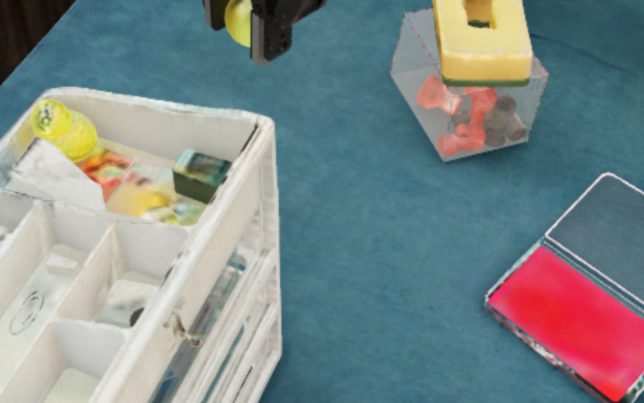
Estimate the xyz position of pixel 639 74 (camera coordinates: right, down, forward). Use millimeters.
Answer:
(292, -117, 935)

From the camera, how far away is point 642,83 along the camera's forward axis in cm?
92.8

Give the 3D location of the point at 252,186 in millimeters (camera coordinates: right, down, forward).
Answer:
(-39, -9, 561)

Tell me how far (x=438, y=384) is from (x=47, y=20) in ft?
2.97

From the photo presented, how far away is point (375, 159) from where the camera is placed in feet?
2.81

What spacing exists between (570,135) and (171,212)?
1.494 ft

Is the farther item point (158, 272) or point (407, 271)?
point (407, 271)

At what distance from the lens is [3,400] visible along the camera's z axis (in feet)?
1.51

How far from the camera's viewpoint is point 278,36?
532mm

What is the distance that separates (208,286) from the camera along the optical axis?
54.1 cm

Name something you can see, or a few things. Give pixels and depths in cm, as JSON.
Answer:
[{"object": "clear box", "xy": [479, 111], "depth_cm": 82.0}, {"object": "yellow sponge", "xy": [492, 48], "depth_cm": 78.3}]

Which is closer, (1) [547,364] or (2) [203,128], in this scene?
(2) [203,128]

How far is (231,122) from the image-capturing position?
55.3cm

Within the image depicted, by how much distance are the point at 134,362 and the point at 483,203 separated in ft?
1.45

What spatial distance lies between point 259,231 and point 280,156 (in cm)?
24.4

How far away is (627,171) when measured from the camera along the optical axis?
0.86m

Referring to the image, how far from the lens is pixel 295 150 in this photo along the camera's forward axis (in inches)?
33.78

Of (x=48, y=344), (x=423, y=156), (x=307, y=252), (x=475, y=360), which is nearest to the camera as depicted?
(x=48, y=344)
